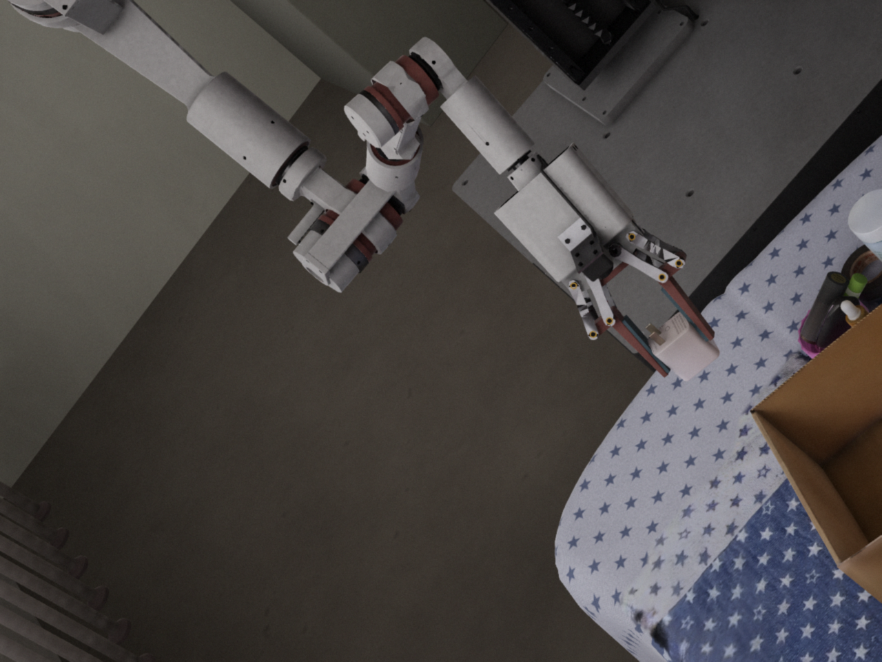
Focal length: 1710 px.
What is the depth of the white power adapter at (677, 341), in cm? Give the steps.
Real size ≈ 5.3 cm
Edges: (660, 326), (706, 366)
Apparent size = sqrt((706 - 660)^2 + (366 - 326)^2) = 61 px
Distance from the camera = focal length * real size / apparent size = 1710 * 5.3 / 61 = 148.6 cm
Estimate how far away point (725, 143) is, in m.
2.00
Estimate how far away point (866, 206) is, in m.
1.54
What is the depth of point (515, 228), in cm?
144.4
